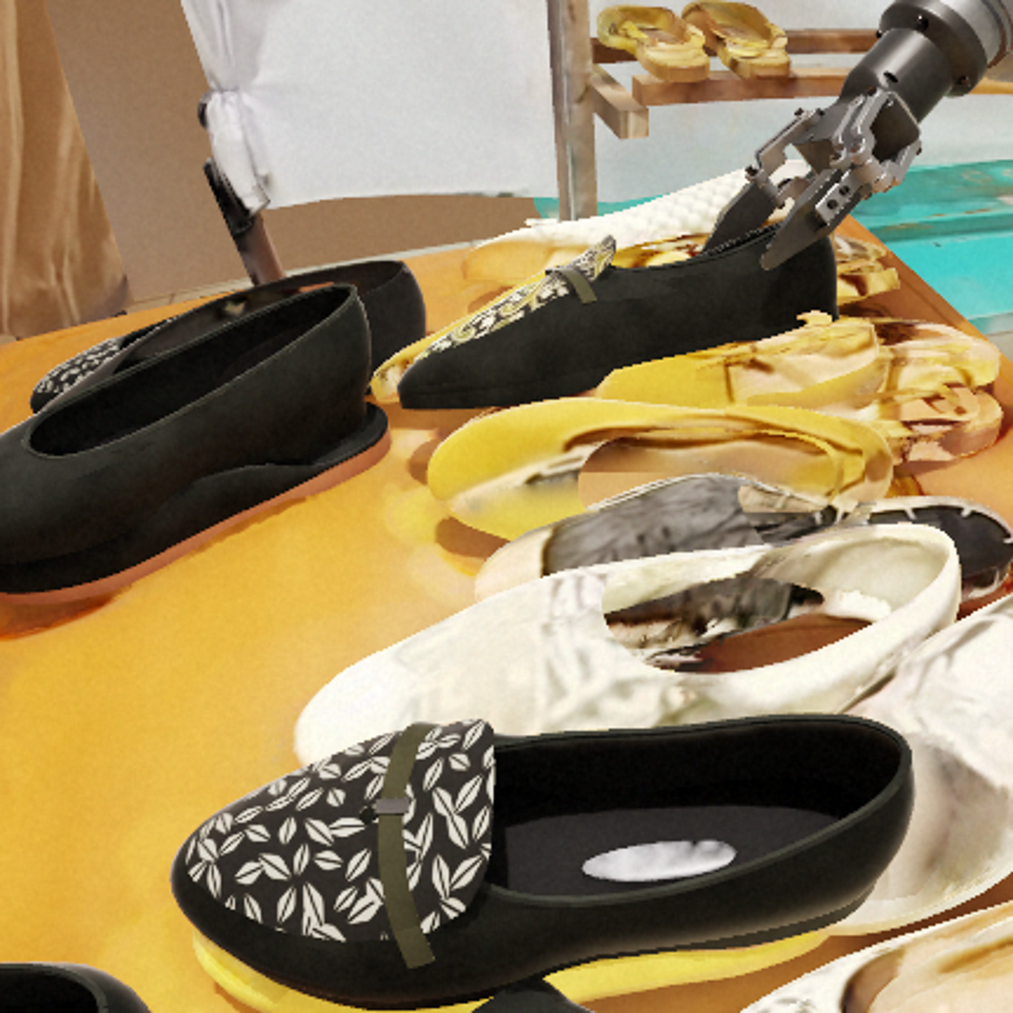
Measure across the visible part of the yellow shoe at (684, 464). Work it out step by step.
Real size: about 22.0 cm
Edges: (427, 471), (893, 459)
Apparent size = sqrt((893 - 427)^2 + (471 - 459)^2) = 466 px
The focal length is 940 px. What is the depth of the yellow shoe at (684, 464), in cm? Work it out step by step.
Depth = focal length * real size / apparent size = 940 * 22.0 / 466 = 44.4 cm
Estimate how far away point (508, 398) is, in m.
0.434
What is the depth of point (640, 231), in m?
0.562
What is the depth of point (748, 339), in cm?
45.5
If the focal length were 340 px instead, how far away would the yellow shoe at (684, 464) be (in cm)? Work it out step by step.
Depth = focal length * real size / apparent size = 340 * 22.0 / 466 = 16.1 cm
